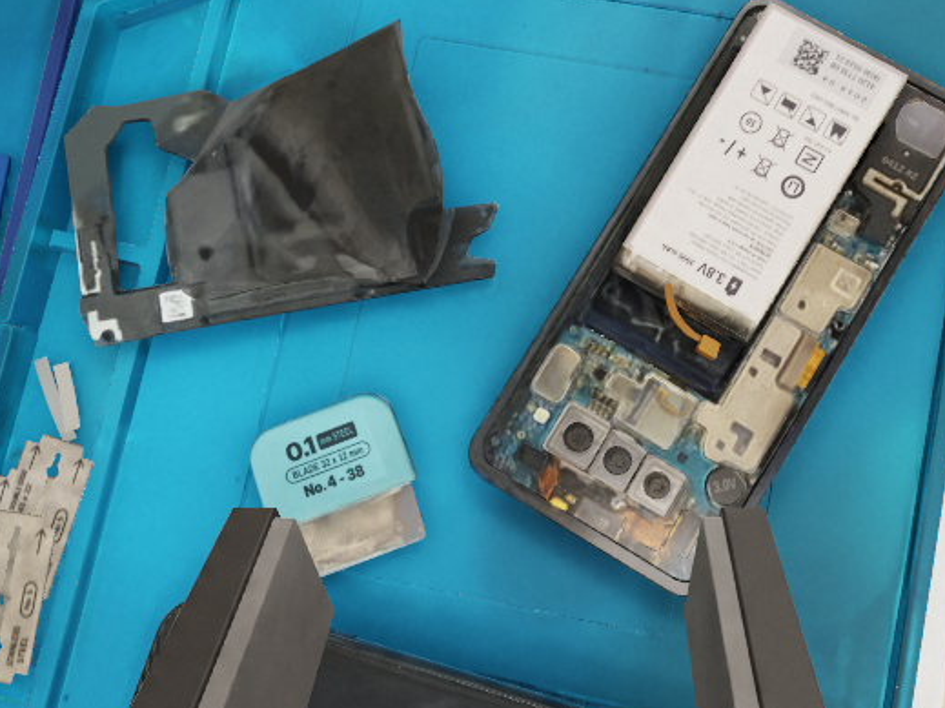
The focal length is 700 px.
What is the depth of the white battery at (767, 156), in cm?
18.1
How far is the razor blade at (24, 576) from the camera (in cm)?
17.7
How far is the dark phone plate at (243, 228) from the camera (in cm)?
18.4
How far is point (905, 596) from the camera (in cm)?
17.7
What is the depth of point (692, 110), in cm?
18.9
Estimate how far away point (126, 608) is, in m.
0.187
